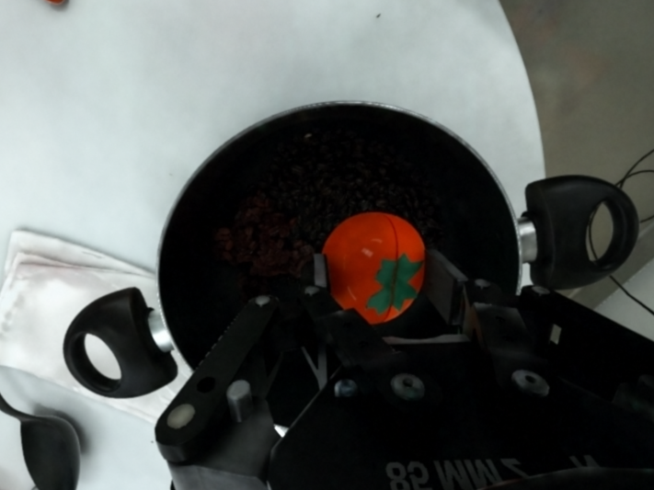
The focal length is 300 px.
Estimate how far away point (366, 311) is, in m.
0.15
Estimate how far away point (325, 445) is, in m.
0.06
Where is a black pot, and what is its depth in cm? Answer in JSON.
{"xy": [190, 316], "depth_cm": 23.9}
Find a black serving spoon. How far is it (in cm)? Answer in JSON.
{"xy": [60, 453], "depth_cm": 36.4}
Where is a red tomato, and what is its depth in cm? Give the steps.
Position in the image: (410, 244)
Edges: (398, 217), (404, 310)
Apparent span = √((404 − 398)² + (310 − 217)²) = 93 px
Actual span ≈ 4.8 cm
Depth = focal length × actual span ÷ apparent span = 300 × 4.8 ÷ 93 = 15.5 cm
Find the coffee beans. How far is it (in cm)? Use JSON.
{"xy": [281, 152], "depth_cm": 26.6}
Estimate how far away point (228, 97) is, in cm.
26.2
